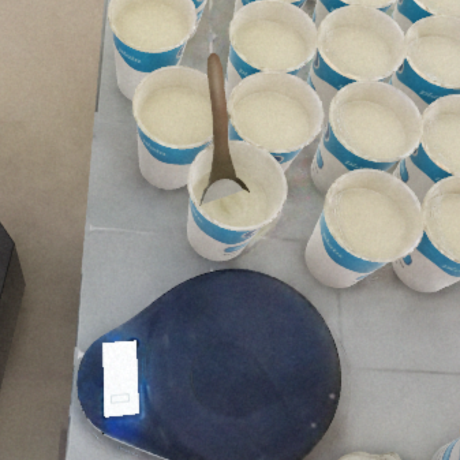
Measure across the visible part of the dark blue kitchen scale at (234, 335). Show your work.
Actual span ≈ 16.0 cm
Opposite edges: (117, 327), (334, 415)
Span in the image = sqrt((334 - 117)^2 + (415 - 327)^2) = 234 px
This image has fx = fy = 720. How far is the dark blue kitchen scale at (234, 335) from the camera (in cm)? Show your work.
Depth = focal length * actual span / span in the image = 720 * 16.0 / 234 = 49.2 cm
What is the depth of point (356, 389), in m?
0.53
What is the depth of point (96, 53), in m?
1.59
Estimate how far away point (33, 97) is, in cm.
152.6
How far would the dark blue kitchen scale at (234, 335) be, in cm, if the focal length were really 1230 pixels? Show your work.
Depth = focal length * actual span / span in the image = 1230 * 16.0 / 234 = 84.1 cm
